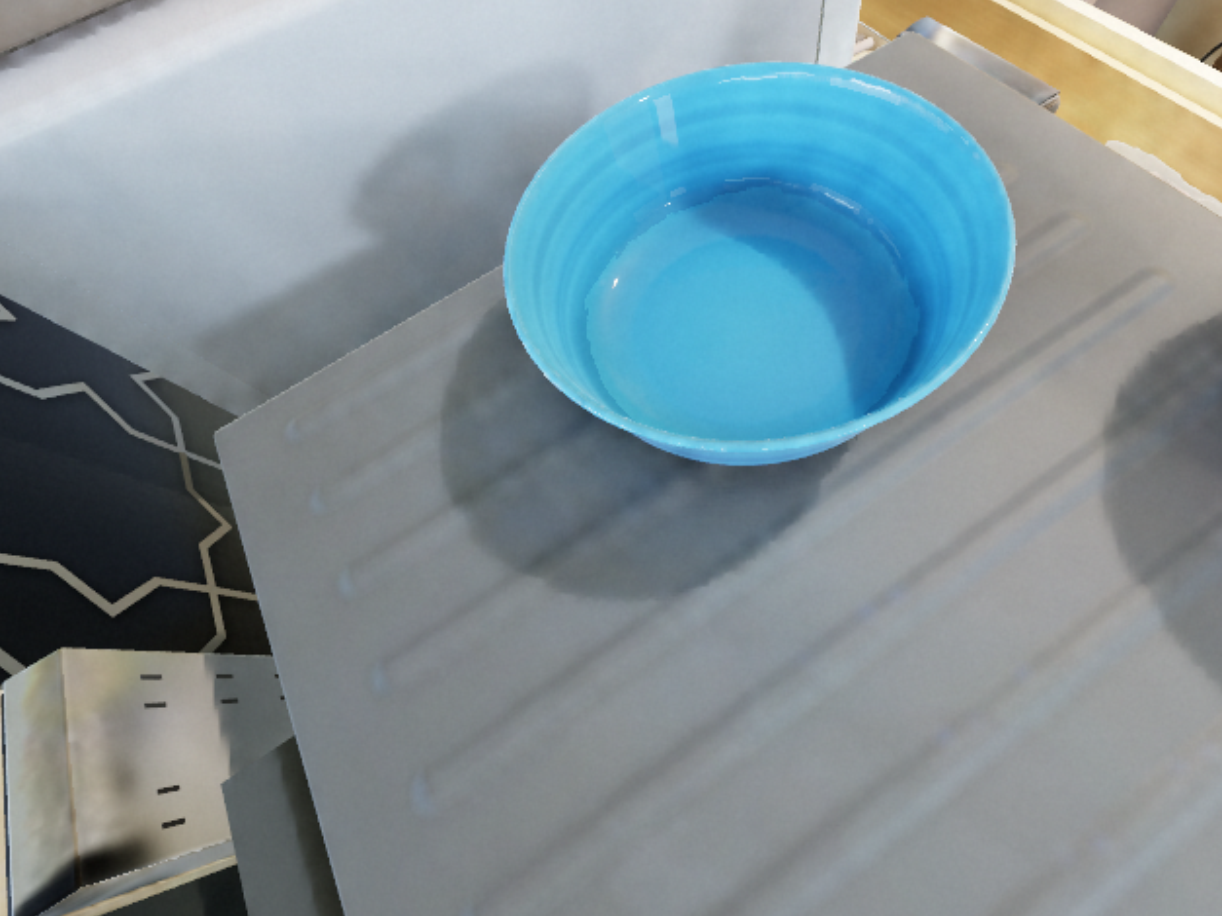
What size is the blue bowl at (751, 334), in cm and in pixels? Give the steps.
True size ≈ 11.5 cm
Edge pixels: (538, 368), (980, 147)
Size in the image = sqrt((980 - 538)^2 + (368 - 147)^2) = 494 px
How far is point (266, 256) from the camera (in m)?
0.23
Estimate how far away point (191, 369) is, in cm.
25.4
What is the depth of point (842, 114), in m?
0.14
